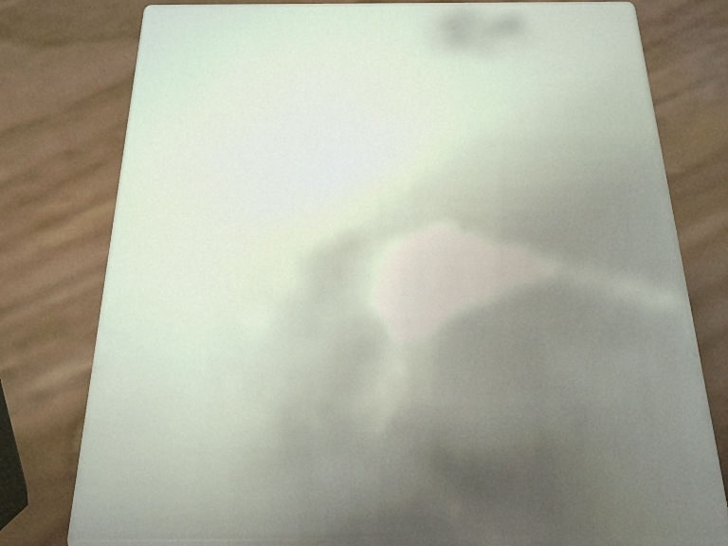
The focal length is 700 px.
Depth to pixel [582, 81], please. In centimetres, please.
roughly 6.9 cm
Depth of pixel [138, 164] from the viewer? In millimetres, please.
roughly 66 mm
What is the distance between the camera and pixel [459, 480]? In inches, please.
roughly 2.2 in
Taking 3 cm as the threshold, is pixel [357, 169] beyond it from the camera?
yes
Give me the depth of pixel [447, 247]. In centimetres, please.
roughly 6.3 cm
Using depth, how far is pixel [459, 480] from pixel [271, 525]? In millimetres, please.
roughly 15 mm
